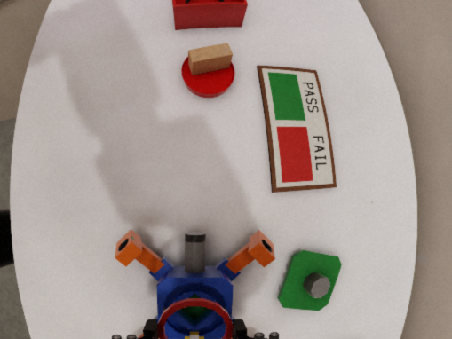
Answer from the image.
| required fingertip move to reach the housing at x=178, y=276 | Left by 1.5 cm / up by 3.0 cm / forward by 4.5 cm |
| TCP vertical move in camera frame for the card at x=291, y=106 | Up |
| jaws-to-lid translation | Right by 12.2 cm / up by 0.7 cm / forward by 5.2 cm |
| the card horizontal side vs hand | Right |
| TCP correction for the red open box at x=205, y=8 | Right by 1.4 cm / up by 32.5 cm |
